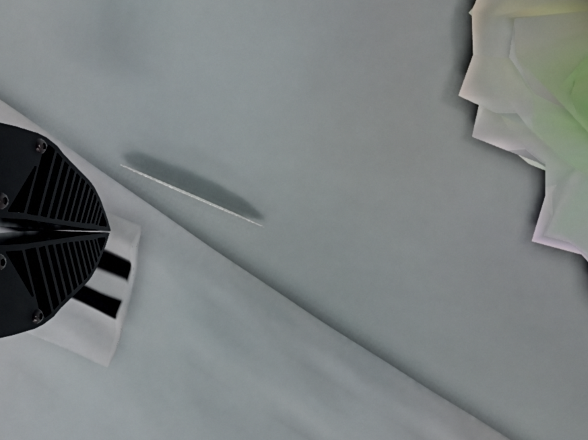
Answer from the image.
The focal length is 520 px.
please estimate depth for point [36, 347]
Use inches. The depth is 9in.
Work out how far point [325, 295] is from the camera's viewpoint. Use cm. Roughly 22cm from the viewpoint.
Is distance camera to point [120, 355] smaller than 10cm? No.
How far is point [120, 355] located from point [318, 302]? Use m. Estimated: 0.09m.
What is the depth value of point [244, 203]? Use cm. Maybe 22cm.
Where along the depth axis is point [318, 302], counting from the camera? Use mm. I'd estimate 225mm.
